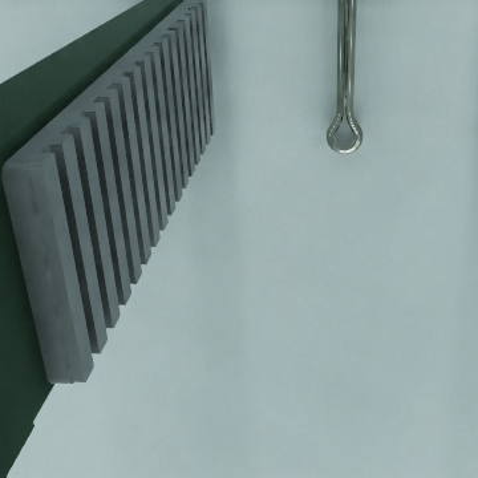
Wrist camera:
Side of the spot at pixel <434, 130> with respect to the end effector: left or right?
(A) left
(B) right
B
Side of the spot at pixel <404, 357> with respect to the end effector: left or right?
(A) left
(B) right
B
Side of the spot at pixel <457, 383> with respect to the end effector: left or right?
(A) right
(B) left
A
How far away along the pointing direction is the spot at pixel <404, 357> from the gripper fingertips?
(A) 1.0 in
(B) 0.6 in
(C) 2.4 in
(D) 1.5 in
B
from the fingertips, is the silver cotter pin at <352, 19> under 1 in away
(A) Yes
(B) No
A
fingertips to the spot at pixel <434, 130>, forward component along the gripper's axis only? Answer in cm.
1.5 cm
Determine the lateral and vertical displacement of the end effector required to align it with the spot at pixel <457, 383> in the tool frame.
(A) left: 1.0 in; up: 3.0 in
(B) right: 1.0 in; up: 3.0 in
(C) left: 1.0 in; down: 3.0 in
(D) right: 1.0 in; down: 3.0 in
D
